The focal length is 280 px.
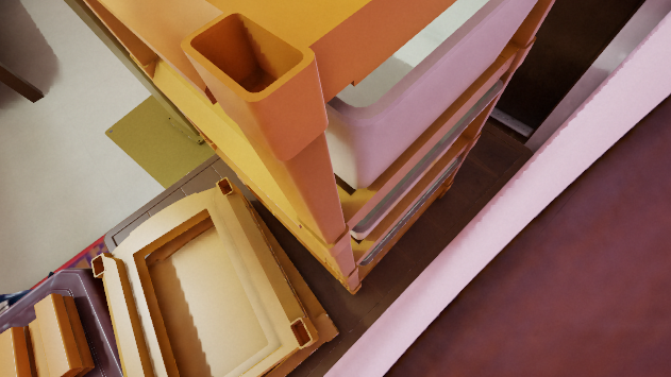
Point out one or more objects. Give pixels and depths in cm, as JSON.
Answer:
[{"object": "loose yellow post", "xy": [56, 359], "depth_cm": 42.3}]

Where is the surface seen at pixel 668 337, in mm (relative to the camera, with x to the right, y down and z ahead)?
(164, 74, 138)

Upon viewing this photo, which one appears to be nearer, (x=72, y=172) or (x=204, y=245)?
(x=204, y=245)

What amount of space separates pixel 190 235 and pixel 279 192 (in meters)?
0.43

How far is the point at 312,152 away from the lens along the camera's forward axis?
103mm

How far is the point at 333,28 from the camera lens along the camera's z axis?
7.7 cm

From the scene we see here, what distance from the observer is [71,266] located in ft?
3.46

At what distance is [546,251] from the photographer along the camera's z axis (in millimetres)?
405

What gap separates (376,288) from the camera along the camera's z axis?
1.678ft

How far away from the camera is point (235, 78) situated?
0.322ft

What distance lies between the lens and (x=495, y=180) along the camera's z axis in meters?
0.58

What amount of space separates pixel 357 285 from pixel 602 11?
784 mm

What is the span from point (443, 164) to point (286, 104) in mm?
343

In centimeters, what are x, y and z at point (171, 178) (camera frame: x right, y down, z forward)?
(-48.7, -2.8, 83.4)

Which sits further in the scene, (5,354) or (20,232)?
(20,232)

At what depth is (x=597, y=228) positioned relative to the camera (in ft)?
1.04

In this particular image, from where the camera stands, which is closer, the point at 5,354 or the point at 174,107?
the point at 5,354

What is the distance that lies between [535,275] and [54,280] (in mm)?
801
